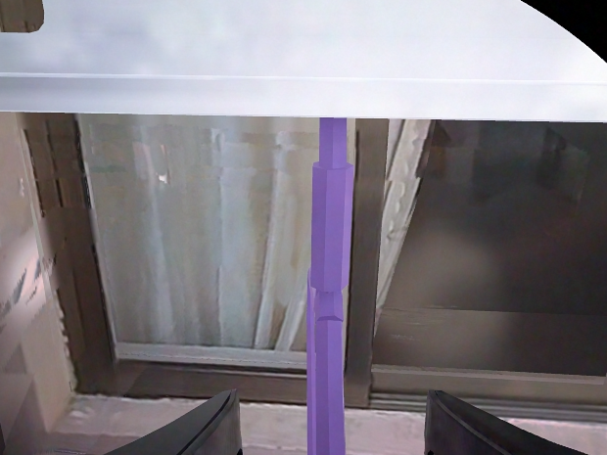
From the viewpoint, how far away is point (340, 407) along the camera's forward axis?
0.090 meters

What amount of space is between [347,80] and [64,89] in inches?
1.75

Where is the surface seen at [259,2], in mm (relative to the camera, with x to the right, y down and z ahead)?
(-7, -34, 74)

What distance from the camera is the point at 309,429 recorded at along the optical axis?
245 mm

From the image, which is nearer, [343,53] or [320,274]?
[343,53]

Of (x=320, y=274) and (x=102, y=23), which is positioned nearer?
(x=102, y=23)

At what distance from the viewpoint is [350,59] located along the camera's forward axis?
0.251 ft

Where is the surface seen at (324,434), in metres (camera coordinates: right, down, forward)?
(0.004, 0.037, 0.087)

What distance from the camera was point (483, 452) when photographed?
0.066 meters

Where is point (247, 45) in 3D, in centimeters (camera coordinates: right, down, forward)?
(-0.9, -2.8, 7.7)

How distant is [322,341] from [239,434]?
0.075 ft

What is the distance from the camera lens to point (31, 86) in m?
0.078

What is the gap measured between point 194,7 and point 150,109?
0.017 m

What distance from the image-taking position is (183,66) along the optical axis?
7.8cm

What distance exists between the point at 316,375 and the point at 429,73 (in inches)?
2.26

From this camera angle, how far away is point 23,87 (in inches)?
3.07

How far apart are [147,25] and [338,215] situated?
0.149 ft

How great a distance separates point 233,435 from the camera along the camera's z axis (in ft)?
0.281

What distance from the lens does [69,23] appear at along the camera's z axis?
7.7cm

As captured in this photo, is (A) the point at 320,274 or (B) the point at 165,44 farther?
(A) the point at 320,274
